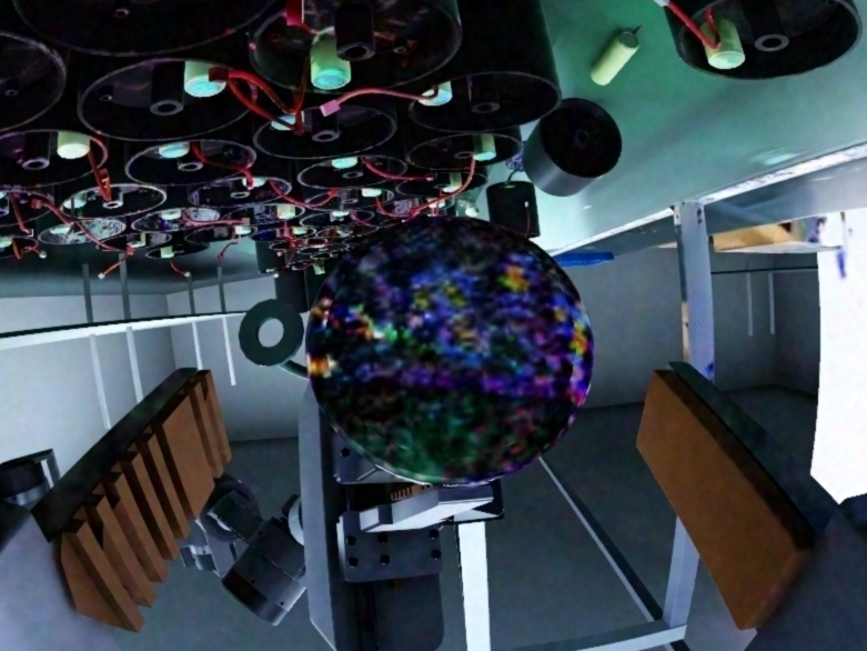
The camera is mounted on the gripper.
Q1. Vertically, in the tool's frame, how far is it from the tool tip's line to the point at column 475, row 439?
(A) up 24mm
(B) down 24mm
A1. (B) down 24mm

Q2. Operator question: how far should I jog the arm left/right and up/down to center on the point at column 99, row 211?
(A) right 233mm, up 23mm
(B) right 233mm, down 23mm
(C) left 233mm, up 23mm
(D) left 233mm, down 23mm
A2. (C) left 233mm, up 23mm

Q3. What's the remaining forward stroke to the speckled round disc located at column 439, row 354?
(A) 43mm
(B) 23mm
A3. (A) 43mm

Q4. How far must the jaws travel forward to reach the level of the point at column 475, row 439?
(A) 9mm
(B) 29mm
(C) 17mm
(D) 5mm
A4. (B) 29mm

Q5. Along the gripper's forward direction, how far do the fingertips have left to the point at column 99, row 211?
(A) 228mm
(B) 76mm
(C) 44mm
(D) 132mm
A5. (A) 228mm

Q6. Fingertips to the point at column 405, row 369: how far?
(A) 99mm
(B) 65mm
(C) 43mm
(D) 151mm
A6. (C) 43mm

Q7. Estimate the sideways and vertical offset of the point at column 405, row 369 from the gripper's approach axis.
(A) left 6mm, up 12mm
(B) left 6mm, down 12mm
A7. (B) left 6mm, down 12mm

